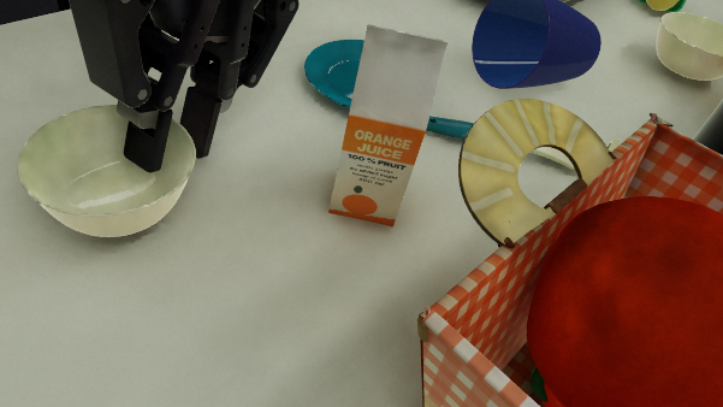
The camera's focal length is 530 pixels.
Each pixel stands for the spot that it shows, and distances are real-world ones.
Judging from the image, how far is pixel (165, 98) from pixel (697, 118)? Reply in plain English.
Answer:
roughly 17.0in
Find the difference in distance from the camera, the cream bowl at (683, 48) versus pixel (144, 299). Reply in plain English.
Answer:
Roughly 9.2in.
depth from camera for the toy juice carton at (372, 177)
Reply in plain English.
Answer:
Its depth is about 11.3in.
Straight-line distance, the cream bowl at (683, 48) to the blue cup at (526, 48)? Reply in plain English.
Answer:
Looks like 5.4in.
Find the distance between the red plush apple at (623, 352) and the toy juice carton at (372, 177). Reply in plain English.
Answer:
About 5.9in, straight-line.
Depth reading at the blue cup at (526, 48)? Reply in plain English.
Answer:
That's 18.6in.
